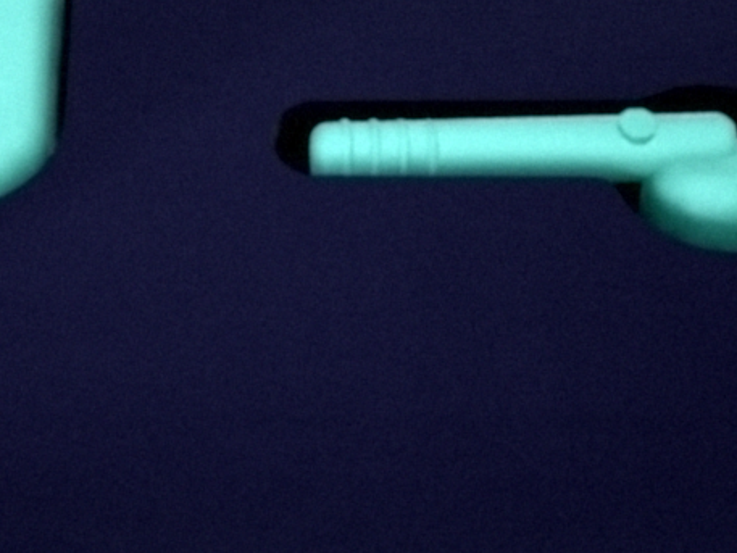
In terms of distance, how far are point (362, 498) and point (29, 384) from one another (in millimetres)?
28

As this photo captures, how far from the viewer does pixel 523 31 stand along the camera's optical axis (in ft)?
0.60

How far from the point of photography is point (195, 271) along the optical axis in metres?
0.16

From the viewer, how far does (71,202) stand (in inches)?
6.52

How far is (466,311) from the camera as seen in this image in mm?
161

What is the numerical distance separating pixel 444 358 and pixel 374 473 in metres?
0.01

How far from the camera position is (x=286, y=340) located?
0.16 m

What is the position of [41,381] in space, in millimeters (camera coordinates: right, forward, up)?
(-26, 154, -8)

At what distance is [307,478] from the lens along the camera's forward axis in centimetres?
14.8

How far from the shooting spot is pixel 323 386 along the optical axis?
6.11 inches

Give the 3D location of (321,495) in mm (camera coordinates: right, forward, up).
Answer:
(-4, 148, -17)

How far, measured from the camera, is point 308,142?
7.06 inches

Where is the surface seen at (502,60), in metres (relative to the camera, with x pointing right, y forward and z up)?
(0.012, 0.180, 0.020)

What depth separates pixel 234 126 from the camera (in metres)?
0.17
